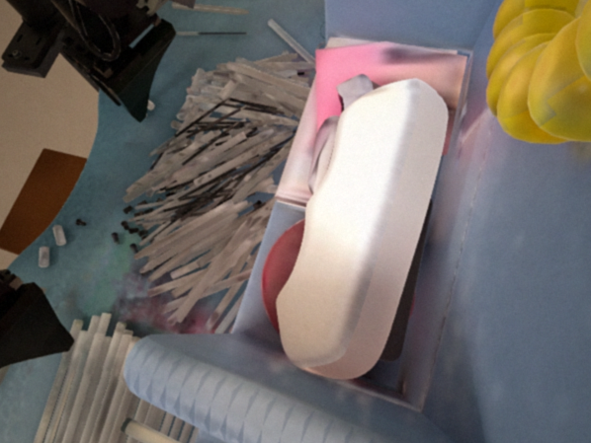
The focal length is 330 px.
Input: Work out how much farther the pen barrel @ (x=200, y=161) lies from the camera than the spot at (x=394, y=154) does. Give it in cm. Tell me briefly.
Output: Roughly 24.2cm farther from the camera.
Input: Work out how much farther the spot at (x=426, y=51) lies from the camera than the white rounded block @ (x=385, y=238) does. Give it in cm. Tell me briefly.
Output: Roughly 9.3cm farther from the camera.
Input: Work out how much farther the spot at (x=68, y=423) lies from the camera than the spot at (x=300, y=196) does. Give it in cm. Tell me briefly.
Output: Roughly 11.3cm farther from the camera.
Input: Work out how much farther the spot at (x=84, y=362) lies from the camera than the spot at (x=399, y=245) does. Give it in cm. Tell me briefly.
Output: Roughly 21.1cm farther from the camera.
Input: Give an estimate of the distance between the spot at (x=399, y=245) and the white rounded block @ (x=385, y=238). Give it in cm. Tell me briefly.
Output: Roughly 0.7cm in a straight line.
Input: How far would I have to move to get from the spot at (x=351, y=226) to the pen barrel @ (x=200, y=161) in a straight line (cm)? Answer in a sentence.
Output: It comes to 28.5cm.
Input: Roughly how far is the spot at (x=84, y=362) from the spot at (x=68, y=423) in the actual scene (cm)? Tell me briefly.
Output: approx 5.9cm
